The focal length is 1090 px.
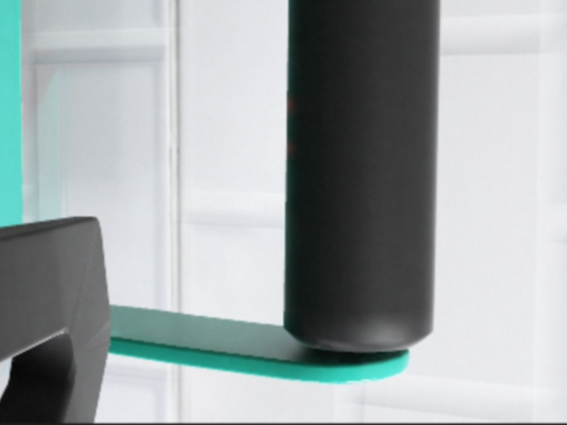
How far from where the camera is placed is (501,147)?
44.8 cm

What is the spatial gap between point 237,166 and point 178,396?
0.117 metres

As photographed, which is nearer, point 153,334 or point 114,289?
point 153,334

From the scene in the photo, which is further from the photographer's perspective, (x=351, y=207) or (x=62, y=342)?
(x=351, y=207)

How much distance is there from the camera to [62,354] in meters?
0.105

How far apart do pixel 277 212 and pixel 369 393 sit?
0.301 ft

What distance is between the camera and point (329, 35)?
0.594ft

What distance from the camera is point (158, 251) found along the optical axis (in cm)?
53.3

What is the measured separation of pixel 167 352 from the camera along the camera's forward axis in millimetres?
201

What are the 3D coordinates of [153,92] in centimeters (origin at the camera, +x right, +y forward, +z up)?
(-6.2, 52.8, 5.8)

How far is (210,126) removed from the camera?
1.688ft

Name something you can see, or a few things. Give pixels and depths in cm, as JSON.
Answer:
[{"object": "teal heat press", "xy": [349, 183], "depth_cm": 18.1}]

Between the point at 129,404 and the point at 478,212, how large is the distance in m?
0.206

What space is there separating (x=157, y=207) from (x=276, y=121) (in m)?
0.077

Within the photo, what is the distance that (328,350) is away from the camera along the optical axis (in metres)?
0.194

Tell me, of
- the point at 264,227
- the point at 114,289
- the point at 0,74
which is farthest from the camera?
the point at 114,289

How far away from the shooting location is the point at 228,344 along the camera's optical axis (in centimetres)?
20.1

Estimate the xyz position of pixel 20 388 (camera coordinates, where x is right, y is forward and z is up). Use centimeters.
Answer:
(-2.4, 10.4, -1.6)
